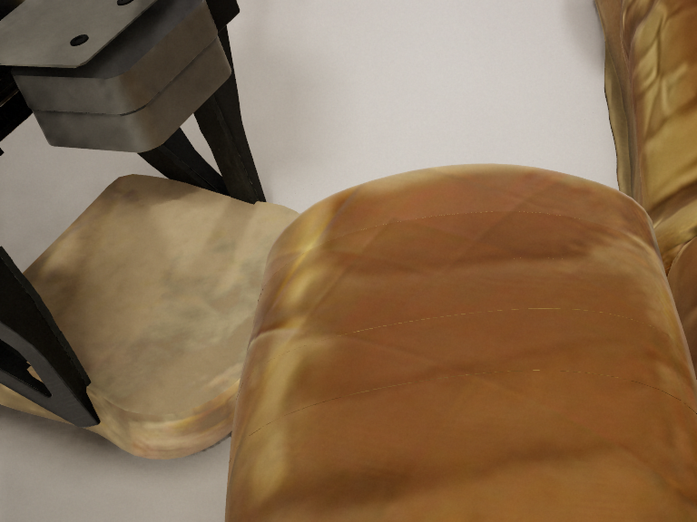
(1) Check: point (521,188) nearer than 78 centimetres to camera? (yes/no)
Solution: Yes.
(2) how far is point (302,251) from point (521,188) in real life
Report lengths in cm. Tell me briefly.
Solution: Approximately 6.0 centimetres.
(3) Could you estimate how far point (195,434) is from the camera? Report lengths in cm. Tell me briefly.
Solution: 39.8 centimetres from the camera.
